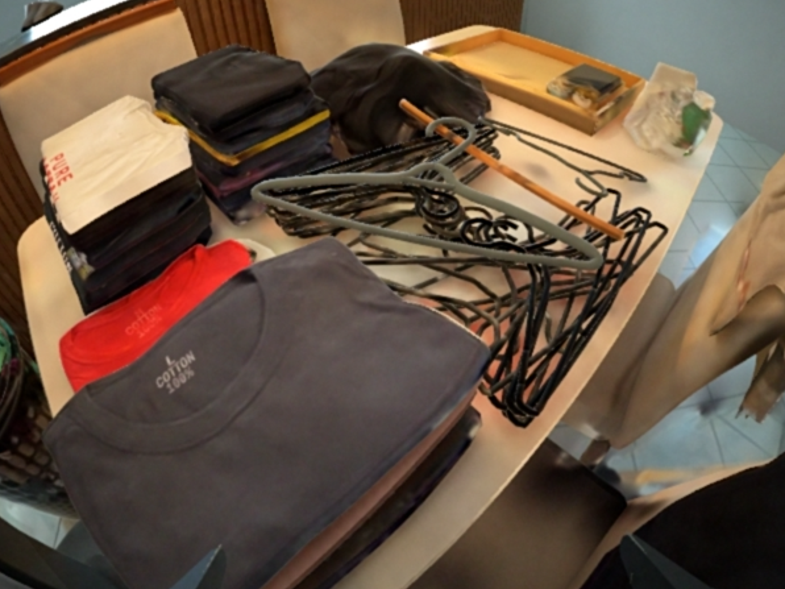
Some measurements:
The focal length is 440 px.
In the photo, the gray plastic hanger located at <532, 258> is found to the right of the gripper.
The gripper is lined up with the surface at <552, 254> once it moves 17 centimetres to the right and 0 centimetres up.
Seen from the gripper's frame, the fingertips reach the surface at <304, 265> by moving 7 centimetres to the left, 1 centimetre up and 26 centimetres forward.
The surface at <343, 506> sits 15 centimetres from the gripper's fingertips.
